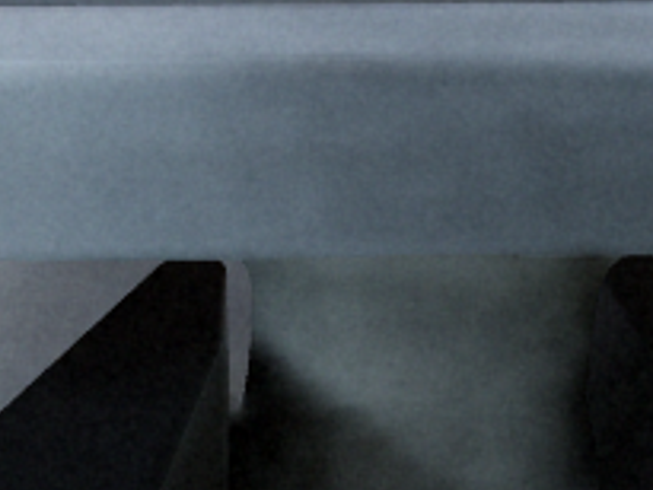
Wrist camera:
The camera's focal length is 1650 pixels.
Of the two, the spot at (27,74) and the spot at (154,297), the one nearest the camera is the spot at (27,74).
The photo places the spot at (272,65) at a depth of 8.0cm.
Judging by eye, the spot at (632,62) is 8.1cm from the camera.
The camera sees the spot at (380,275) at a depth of 9.1cm.
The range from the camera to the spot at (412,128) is 8.3cm.
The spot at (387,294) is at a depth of 9.2cm.
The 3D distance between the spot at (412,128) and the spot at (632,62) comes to 1.1cm.
